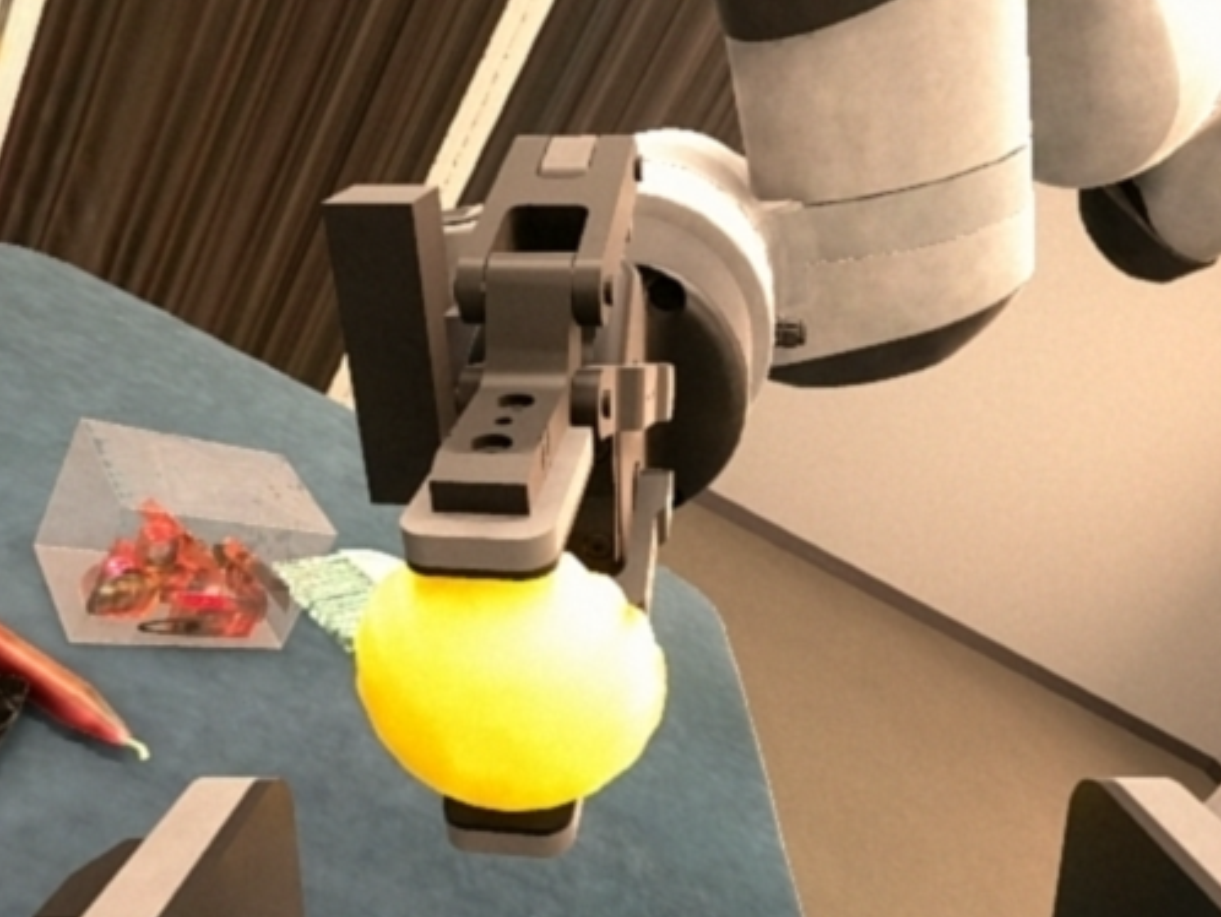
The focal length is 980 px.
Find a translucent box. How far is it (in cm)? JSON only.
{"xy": [221, 528], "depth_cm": 47.0}
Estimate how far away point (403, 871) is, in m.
0.447
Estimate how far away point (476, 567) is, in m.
0.134
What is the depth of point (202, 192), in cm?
101.5
